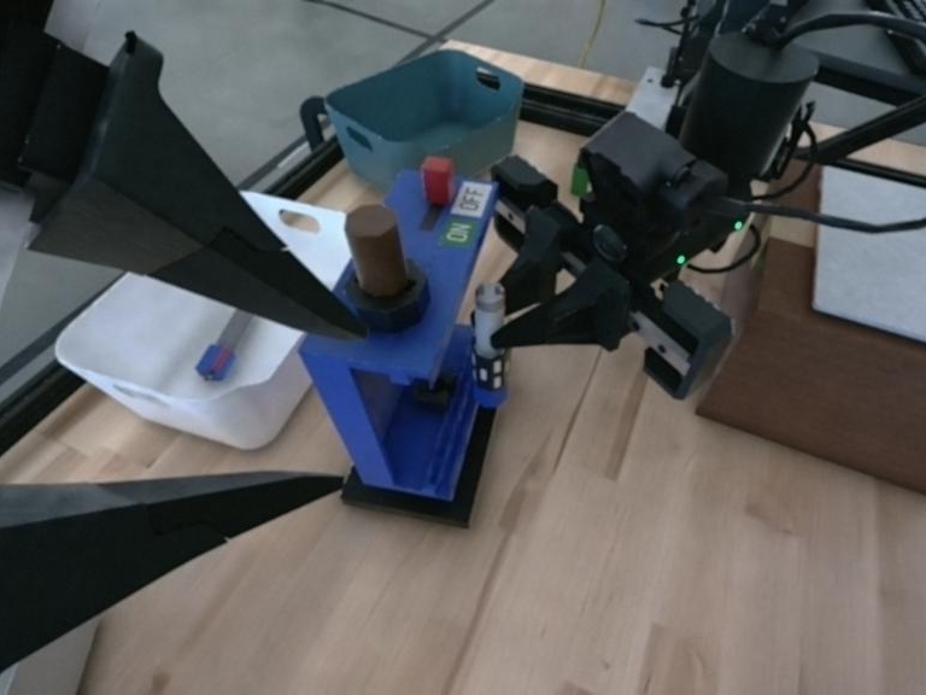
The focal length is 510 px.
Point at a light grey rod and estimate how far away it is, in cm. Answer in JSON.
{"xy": [484, 304], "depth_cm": 26.4}
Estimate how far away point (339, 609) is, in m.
0.313
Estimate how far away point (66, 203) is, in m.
0.089
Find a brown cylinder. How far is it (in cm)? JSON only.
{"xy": [365, 244], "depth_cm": 19.5}
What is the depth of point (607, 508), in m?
0.359
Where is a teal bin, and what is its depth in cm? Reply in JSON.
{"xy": [412, 101], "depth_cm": 61.9}
